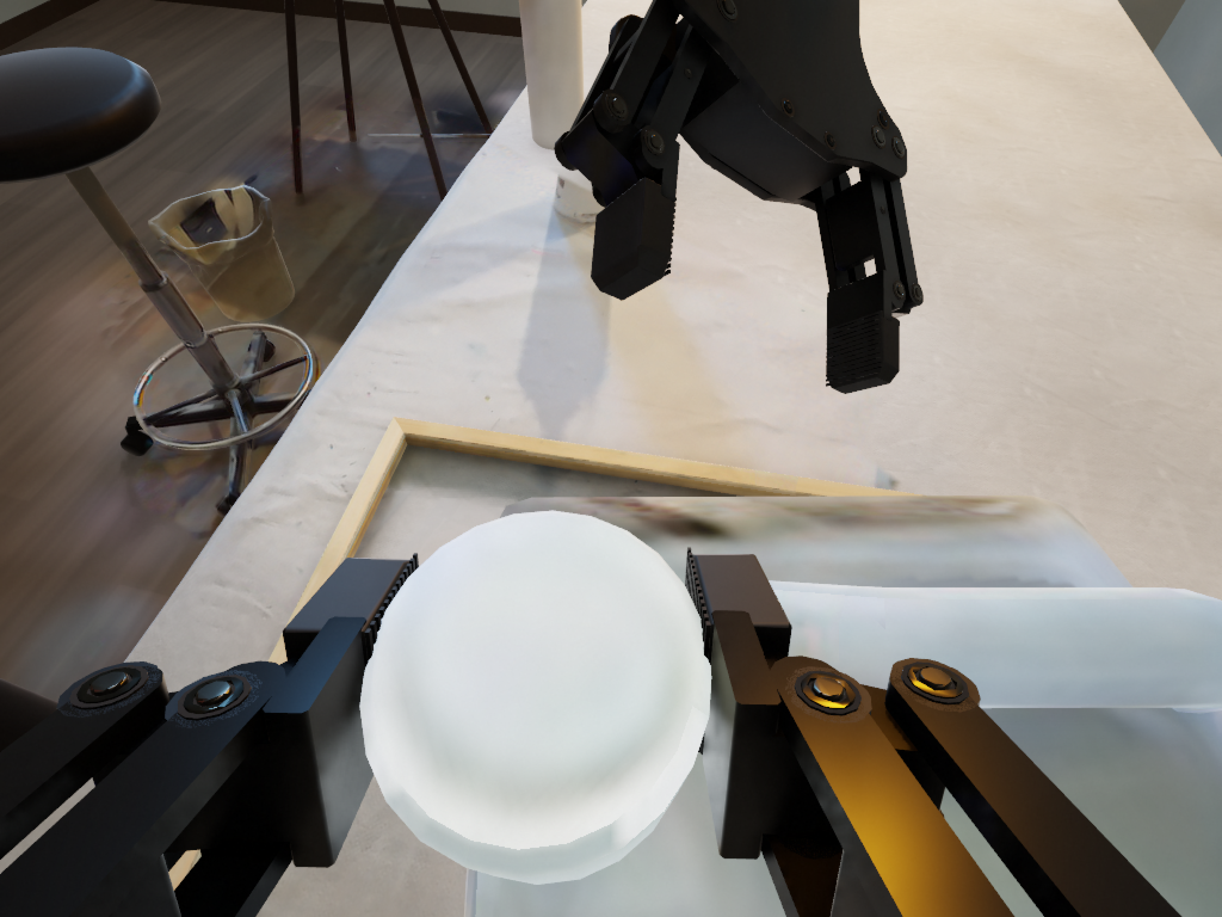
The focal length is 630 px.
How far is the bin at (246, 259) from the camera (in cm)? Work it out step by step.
Actual span ≈ 35.0 cm
Edges: (204, 192), (238, 320)
Span in pixels = √((238 - 204)² + (320 - 192)²) = 132 px
Depth = focal length × actual span / span in pixels = 630 × 35.0 / 132 = 167.0 cm
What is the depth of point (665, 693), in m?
0.063
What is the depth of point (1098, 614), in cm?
11.2
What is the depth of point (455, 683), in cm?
6.4
